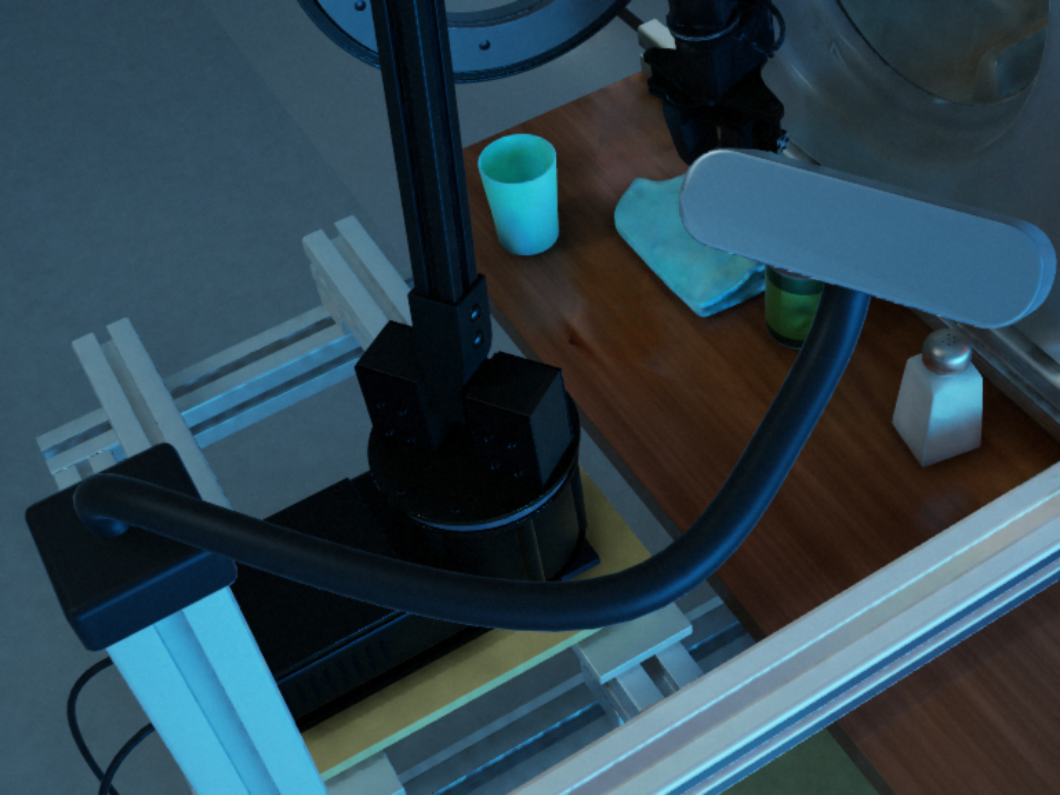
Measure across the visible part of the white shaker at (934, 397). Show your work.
Real size ≈ 4.6 cm
Endpoints: (897, 397), (982, 397)
Apparent size = 982 - 897 = 85 px
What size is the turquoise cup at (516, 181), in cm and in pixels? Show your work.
Real size ≈ 7.7 cm
Endpoints: (515, 134), (520, 255)
Apparent size = √((520 - 515)² + (255 - 134)²) = 121 px
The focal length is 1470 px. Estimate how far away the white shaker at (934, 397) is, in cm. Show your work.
Depth = focal length · real size / apparent size = 1470 · 4.6 / 85 = 79.6 cm
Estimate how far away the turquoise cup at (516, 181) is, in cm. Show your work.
Depth = focal length · real size / apparent size = 1470 · 7.7 / 121 = 93.5 cm
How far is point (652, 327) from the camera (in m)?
0.896
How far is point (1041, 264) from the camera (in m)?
0.332
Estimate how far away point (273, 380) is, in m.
0.942
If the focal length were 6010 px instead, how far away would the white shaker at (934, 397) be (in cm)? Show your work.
Depth = focal length · real size / apparent size = 6010 · 4.6 / 85 = 325.2 cm
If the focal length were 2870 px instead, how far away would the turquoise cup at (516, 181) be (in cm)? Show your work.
Depth = focal length · real size / apparent size = 2870 · 7.7 / 121 = 182.6 cm
